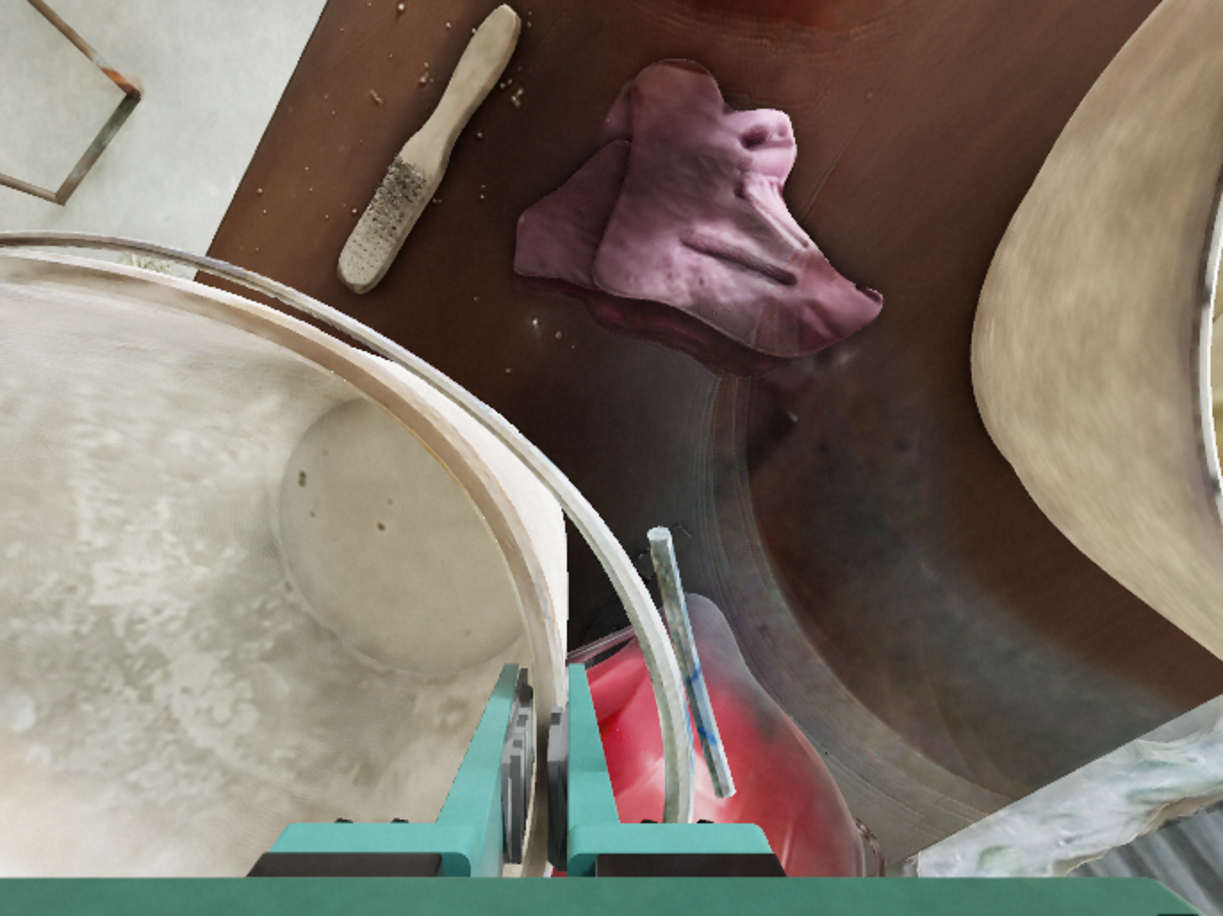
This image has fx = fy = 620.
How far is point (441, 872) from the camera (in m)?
0.079
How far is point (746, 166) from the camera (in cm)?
38.1
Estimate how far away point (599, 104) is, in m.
0.419
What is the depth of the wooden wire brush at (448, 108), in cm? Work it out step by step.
Actual size ~ 22.0 cm
Edge pixels: (348, 286), (507, 6)
Size in the image = sqrt((507 - 348)**2 + (286 - 6)**2) = 322 px
Depth = focal length * actual size / size in the image = 620 * 22.0 / 322 = 42.4 cm
